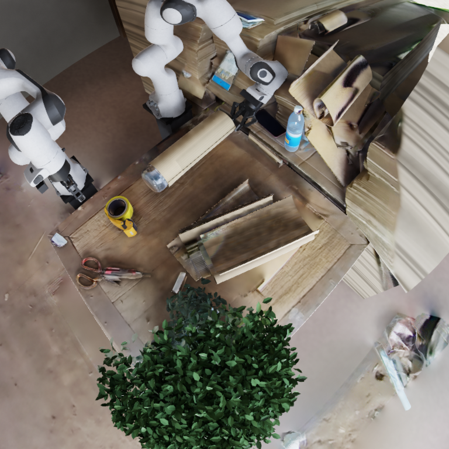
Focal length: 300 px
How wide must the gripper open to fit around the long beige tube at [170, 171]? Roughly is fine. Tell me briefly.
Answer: Around 12 cm, I'd say.
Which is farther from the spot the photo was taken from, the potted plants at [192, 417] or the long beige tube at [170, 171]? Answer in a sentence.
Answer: The long beige tube is the farther one.
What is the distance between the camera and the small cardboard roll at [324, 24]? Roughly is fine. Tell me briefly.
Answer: Depth: 107 cm.
